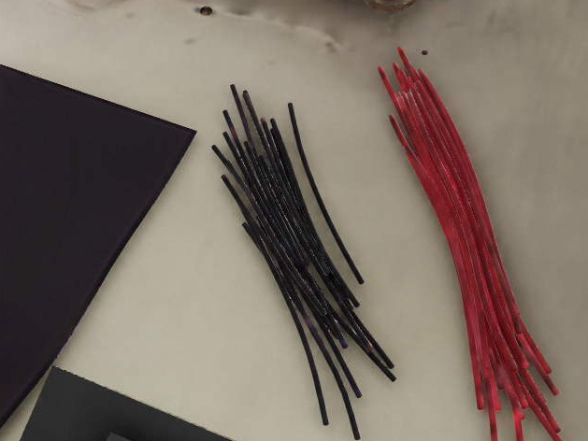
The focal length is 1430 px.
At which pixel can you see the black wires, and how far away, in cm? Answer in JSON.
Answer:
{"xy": [261, 135], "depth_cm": 36.2}

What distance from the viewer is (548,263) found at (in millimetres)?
343

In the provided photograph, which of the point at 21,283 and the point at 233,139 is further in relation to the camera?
the point at 233,139

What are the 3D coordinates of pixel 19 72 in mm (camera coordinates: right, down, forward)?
(-73, -39, 379)

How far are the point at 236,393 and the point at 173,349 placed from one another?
1.9 centimetres

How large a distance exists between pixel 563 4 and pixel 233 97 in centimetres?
9.6

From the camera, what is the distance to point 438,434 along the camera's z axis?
0.317m

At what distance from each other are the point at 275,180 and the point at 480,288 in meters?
0.061

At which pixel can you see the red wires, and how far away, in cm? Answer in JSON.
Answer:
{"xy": [504, 349], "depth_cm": 32.3}

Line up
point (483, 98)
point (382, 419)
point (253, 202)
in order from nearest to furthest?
point (382, 419), point (253, 202), point (483, 98)

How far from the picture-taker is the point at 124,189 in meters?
0.356

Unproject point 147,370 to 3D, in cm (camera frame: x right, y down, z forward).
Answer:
(-3.4, 3.4, 32.8)

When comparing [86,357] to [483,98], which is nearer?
[86,357]

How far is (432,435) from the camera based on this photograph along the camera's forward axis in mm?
317

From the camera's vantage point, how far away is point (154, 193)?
0.355 metres

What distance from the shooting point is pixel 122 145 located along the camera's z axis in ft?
1.194

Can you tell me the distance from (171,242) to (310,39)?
75mm

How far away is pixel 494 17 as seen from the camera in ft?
1.279

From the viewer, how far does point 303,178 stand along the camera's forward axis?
35.9 cm
